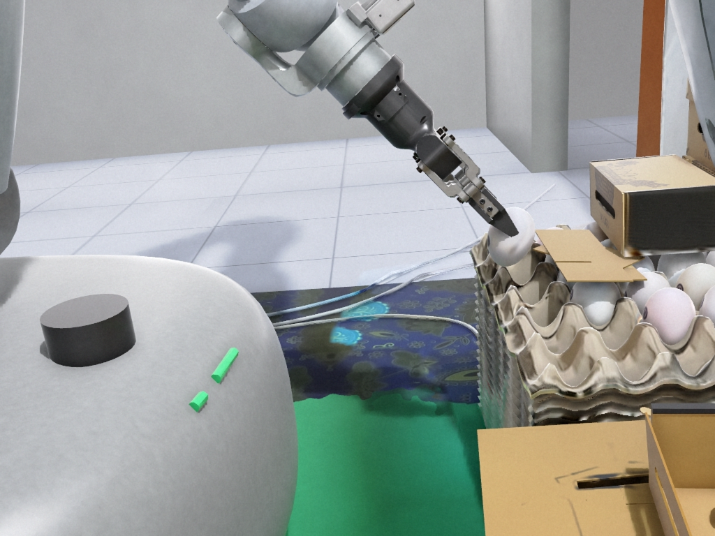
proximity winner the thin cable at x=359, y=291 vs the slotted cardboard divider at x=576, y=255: slotted cardboard divider
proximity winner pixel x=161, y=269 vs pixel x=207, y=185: pixel x=161, y=269
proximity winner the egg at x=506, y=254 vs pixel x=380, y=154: egg at x=506, y=254
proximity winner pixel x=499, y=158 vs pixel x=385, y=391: pixel x=385, y=391
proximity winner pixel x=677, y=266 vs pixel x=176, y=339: pixel x=176, y=339
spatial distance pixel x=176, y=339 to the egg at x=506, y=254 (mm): 318
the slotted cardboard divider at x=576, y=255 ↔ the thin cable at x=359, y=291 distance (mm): 627
